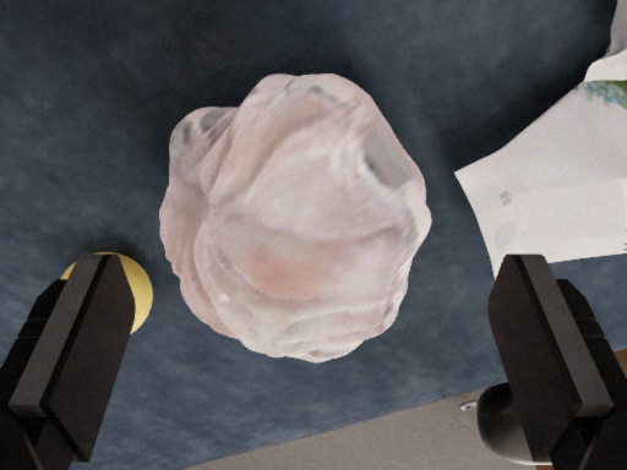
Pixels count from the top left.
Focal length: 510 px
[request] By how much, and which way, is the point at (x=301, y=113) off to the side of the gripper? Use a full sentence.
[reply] I need to move sideways to line up with the point at (x=301, y=113), and the move is 4 mm to the left.
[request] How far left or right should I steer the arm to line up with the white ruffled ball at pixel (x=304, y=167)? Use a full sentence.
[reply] For the fingers to line up with the white ruffled ball at pixel (x=304, y=167), the hand should shift 3 mm to the left.
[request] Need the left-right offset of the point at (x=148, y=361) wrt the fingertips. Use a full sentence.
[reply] To line the gripper up with the point at (x=148, y=361), it needs to move 122 mm to the left.
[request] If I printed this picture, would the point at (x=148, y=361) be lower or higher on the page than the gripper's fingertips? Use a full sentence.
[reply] In the picture, the point at (x=148, y=361) appears lower than the gripper's fingertips.
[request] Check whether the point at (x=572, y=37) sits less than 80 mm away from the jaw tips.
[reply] Nope
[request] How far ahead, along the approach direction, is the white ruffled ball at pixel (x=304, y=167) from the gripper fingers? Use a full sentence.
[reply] Measured along the approach axis, the fingertips are short of the white ruffled ball at pixel (x=304, y=167) by 53 mm.
